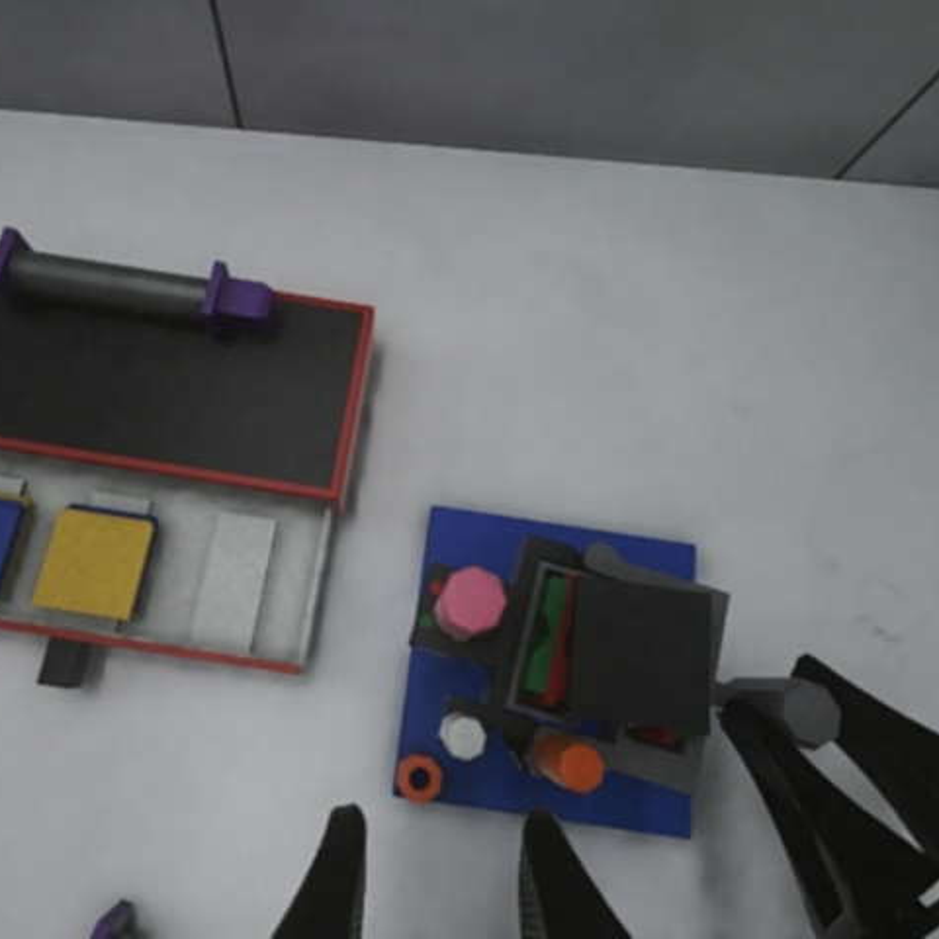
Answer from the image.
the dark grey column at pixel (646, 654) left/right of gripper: right
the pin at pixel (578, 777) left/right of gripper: right
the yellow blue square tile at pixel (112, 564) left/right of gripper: left
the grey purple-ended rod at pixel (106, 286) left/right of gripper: left
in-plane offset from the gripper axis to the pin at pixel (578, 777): right 4.5cm; down 3.5cm
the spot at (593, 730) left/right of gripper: right
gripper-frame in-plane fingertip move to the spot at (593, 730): right 8.6cm; down 10.0cm
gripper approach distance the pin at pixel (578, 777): 6.6cm
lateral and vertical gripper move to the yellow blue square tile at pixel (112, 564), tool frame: left 15.5cm; down 2.0cm
